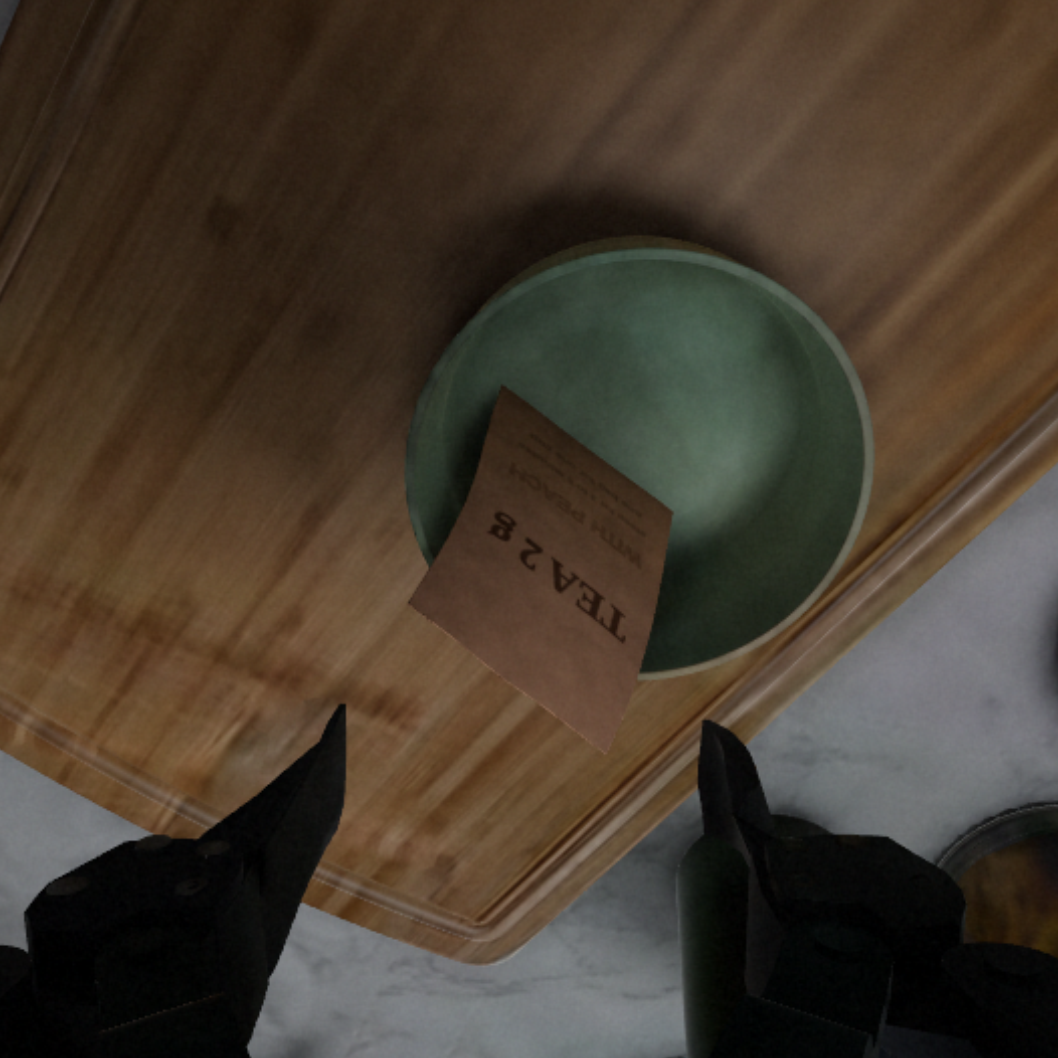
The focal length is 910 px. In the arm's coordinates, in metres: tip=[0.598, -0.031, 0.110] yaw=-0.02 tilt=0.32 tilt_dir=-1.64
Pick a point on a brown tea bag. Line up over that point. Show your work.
Brown tea bag: at (584, 542)
Where the gripper would land: (529, 685)
Gap right in the picture ~ 0.014 m
Gap up in the picture ~ 0.017 m
Picture right, in the arm's axes = (cos(yaw), sin(yaw)) = (cos(-0.02), sin(-0.02)) = (1.000, -0.020)
Picture up, in the arm's axes = (-sin(yaw), cos(yaw)) = (0.020, 1.000)
Move = gap right * picture right + gap up * picture up = 0.014 * (1.000, -0.020) + 0.017 * (0.020, 1.000) = (0.014, 0.017) m
Target = tip + move = (0.598, -0.031) + (0.014, 0.017) = (0.612, -0.014) m
Distance to move = sqrt(0.014**2 + 0.017**2) = 0.022 m
Already lined up (within 0.02 m)? 0.022 >= 0.02, so no
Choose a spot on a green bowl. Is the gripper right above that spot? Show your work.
Green bowl: at (731, 443)
Where the gripper would land: (529, 685)
Gap right in the picture ~ 0.057 m
Gap up in the picture ~ 0.034 m
Picture right, in the arm's axes = (cos(yaw), sin(yaw)) = (cos(-0.02), sin(-0.02)) = (1.000, -0.020)
Picture up, in the arm's axes = (-sin(yaw), cos(yaw)) = (0.020, 1.000)
Move = gap right * picture right + gap up * picture up = 0.057 * (1.000, -0.020) + 0.034 * (0.020, 1.000) = (0.058, 0.033) m
Target = tip + move = (0.598, -0.031) + (0.058, 0.033) = (0.656, 0.002) m
Distance to move = sqrt(0.058**2 + 0.033**2) = 0.067 m
Lined up (within 0.02 m)? 0.067 >= 0.02, so no
